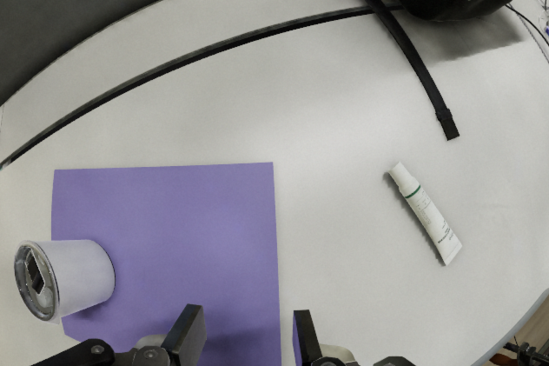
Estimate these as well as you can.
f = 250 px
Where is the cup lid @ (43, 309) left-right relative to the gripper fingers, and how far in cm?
21.7cm to the left
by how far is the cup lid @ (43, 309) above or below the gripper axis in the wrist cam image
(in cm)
7.2cm down
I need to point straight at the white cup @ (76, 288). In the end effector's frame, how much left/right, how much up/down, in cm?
18.1cm to the left, then 4.7cm down
